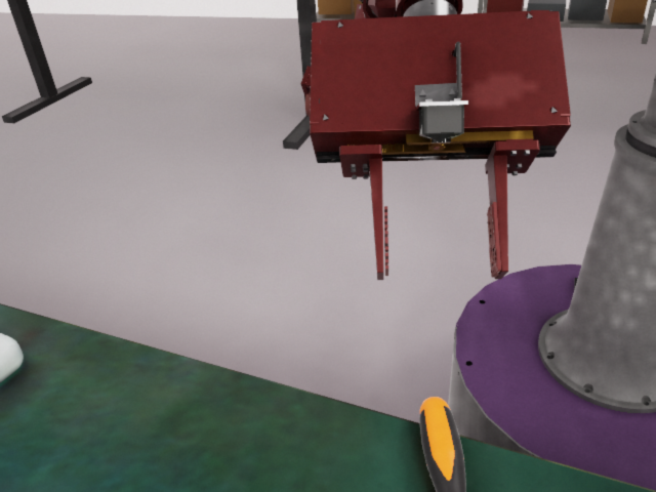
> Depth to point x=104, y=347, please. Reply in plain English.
Close to 46.7 cm.
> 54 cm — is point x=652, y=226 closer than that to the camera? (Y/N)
N
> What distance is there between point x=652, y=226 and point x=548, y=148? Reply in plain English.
Looks like 51.9 cm.
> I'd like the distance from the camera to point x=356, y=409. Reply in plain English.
Roughly 40.1 cm.
